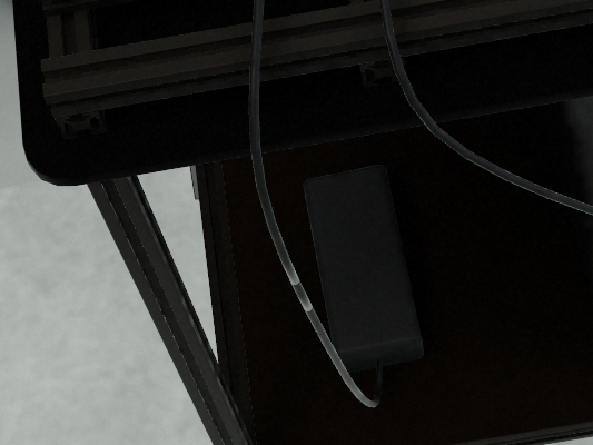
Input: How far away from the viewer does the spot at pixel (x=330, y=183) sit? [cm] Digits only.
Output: 139.5
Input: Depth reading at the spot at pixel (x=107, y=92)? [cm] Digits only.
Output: 88.0
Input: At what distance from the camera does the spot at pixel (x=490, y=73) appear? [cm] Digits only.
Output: 89.9
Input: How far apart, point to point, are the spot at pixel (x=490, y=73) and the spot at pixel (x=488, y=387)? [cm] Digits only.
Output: 48.9
